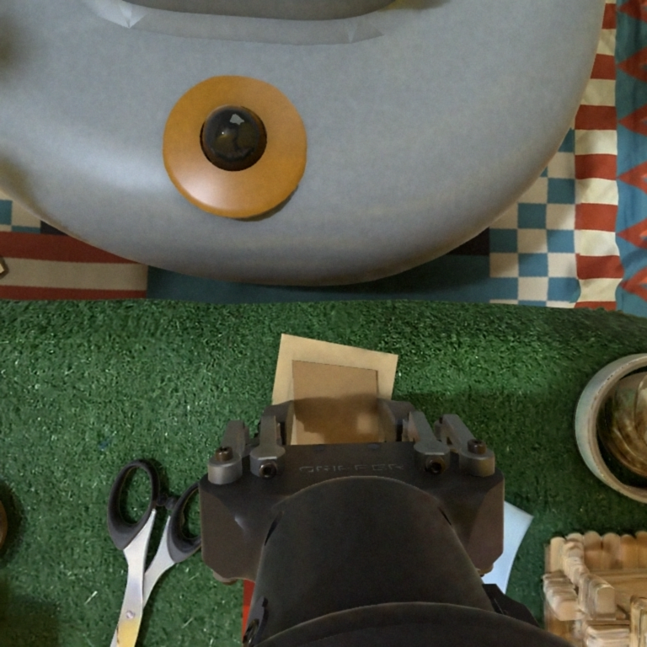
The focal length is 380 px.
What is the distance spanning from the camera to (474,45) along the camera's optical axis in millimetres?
256

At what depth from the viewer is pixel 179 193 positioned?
256 millimetres

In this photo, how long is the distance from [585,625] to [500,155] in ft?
0.92

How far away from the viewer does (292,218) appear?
0.26 m

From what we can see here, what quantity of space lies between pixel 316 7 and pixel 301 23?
14mm

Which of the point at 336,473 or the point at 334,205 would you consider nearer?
the point at 336,473

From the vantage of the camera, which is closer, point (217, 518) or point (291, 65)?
point (217, 518)

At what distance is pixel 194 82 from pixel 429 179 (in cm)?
17.0

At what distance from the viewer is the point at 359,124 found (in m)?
0.25

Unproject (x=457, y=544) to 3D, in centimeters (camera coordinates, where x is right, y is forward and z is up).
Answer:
(2.7, 7.6, -4.4)

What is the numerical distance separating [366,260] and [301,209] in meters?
0.07

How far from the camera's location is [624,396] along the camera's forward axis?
218mm

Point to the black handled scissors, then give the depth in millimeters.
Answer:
[136, 553], 222 millimeters

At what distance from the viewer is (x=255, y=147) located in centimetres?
24.1

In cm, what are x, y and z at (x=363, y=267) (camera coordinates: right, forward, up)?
(3.4, 31.6, 4.7)

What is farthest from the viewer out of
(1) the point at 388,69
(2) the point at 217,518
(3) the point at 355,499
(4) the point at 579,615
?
(1) the point at 388,69

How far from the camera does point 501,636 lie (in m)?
0.04

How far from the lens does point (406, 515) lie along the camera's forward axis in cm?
7.5
